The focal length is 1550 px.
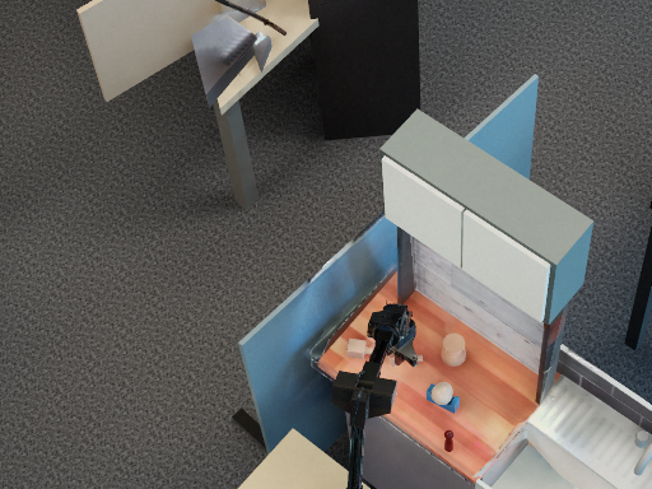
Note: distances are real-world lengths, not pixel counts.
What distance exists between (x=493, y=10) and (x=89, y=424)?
1467 millimetres

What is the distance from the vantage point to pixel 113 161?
149.49 inches

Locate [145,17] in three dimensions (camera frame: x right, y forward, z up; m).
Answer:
(-0.369, 3.168, 0.466)

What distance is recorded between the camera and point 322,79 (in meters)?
3.564

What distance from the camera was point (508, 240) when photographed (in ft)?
7.617

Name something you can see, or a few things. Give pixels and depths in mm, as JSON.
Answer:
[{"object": "beige wooden toy", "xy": [361, 348], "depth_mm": 2884}, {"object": "beige container", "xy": [455, 341], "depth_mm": 2848}]

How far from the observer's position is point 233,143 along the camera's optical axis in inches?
135.97

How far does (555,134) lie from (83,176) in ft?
3.790

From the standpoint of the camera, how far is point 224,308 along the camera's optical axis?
357.5 cm

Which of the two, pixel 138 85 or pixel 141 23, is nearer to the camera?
pixel 141 23

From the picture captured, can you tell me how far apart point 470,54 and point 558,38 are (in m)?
0.225

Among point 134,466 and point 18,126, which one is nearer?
point 134,466

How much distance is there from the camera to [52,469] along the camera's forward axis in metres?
3.406

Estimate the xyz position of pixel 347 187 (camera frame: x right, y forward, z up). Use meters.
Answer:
(0.050, 3.714, 0.136)

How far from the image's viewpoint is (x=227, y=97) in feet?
10.764

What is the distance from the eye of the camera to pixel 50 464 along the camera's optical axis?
3413mm

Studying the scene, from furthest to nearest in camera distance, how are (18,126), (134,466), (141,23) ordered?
1. (18,126)
2. (134,466)
3. (141,23)

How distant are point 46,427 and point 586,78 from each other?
1.554m
